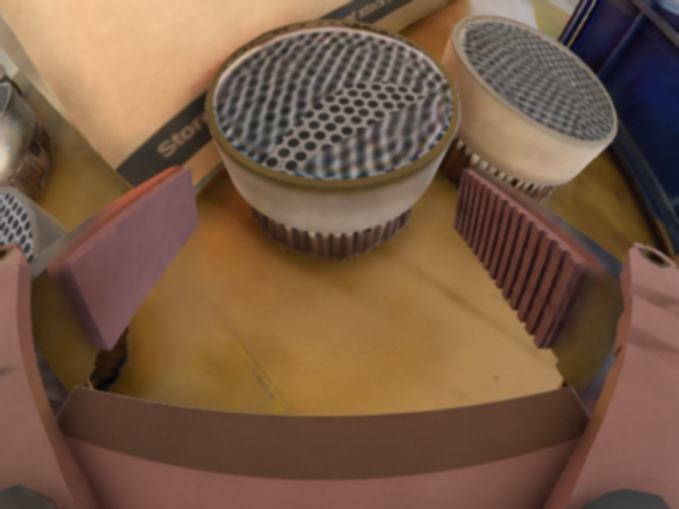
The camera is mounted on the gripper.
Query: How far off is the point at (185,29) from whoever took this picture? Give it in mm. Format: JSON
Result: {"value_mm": 76}
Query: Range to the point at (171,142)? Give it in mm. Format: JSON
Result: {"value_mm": 106}
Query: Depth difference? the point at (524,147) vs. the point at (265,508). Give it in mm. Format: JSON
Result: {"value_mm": 87}
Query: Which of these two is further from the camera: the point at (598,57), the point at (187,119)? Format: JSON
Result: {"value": "point at (598,57)"}
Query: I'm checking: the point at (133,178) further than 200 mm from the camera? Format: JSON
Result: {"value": false}
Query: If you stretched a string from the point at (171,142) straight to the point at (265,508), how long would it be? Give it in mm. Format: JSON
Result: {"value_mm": 121}
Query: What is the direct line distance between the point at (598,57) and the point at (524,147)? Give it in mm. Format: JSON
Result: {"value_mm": 167}
